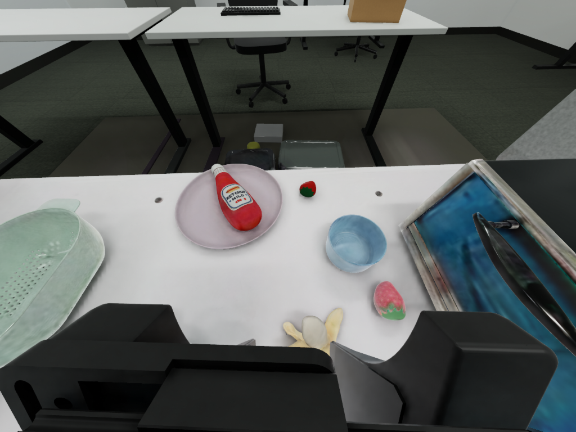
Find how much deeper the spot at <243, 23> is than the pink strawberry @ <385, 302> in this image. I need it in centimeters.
roughly 68.4 centimetres
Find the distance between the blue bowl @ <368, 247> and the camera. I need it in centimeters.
roughly 41.0 centimetres
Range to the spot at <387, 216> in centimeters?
roughly 46.2 centimetres
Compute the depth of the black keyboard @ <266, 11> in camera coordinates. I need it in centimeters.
roughly 110.6 centimetres
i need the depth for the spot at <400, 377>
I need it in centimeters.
roughly 5.4 centimetres
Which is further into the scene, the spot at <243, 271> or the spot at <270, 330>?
the spot at <243, 271>
